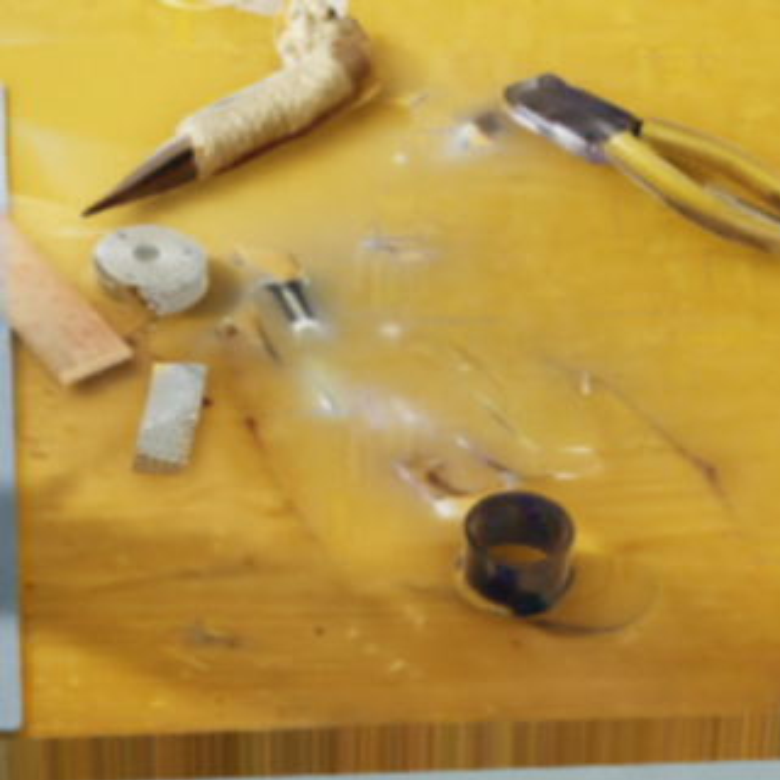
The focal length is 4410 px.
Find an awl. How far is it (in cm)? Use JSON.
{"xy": [276, 115], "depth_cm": 136.0}
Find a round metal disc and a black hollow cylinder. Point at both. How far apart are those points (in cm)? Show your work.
Round metal disc: pixel (162, 262), depth ≈ 131.2 cm
Black hollow cylinder: pixel (513, 525), depth ≈ 123.9 cm
Gap in the image plane ≈ 13.3 cm
Depth gap = 131.2 - 123.9 = 7.3 cm
Distance = √(gap in the image plane² + depth gap²) = √(13.3² + 7.3²) = 15.2 cm
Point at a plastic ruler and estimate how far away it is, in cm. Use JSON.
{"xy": [28, 274], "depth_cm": 131.0}
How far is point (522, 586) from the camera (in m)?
1.217
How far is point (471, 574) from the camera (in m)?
1.223
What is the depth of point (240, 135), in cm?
135.3
